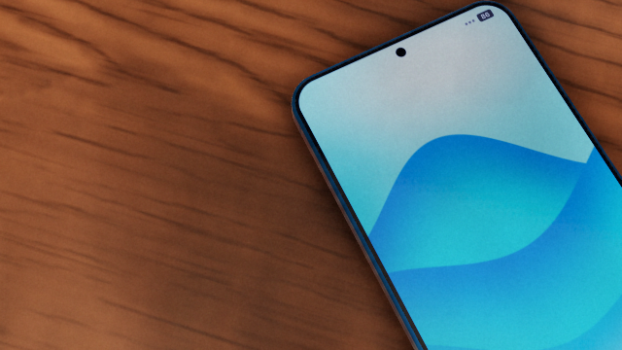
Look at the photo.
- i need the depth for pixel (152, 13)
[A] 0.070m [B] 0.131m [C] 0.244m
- C
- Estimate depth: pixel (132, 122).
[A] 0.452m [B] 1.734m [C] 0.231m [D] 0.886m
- C
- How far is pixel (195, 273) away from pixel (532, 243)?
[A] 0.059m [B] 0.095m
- B
